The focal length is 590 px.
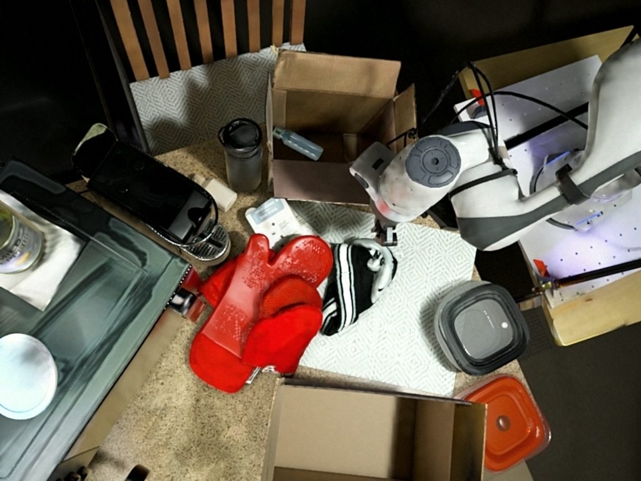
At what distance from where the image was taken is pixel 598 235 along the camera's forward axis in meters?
1.339

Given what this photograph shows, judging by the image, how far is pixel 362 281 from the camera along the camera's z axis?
4.138ft

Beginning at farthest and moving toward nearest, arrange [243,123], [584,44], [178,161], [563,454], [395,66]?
[563,454] > [584,44] > [178,161] > [395,66] > [243,123]

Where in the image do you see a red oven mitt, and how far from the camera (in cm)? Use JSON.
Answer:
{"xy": [215, 279], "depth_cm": 120.0}

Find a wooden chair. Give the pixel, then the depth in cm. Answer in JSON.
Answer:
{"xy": [136, 58], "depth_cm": 146.8}

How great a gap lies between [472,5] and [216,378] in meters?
2.039

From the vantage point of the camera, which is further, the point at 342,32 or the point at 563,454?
the point at 342,32

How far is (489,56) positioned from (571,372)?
1.317 meters

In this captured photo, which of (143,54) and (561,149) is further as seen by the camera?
(143,54)

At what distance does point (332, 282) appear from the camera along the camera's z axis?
1279 millimetres

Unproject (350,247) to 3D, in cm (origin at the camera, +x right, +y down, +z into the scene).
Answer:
(6.3, 1.5, 124.7)

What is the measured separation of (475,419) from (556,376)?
1.401 meters

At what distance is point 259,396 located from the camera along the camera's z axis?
122.7cm

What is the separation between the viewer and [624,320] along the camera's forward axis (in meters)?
1.315

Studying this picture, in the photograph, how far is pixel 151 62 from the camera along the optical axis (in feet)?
7.515

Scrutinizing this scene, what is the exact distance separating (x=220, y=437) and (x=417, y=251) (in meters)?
0.583

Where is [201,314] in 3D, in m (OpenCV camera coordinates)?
(-0.252, 0.156, 1.251)

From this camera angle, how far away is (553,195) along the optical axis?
756 millimetres

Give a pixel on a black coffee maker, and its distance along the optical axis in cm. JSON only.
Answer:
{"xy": [149, 184], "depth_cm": 107.1}

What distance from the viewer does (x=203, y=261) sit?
4.030 feet
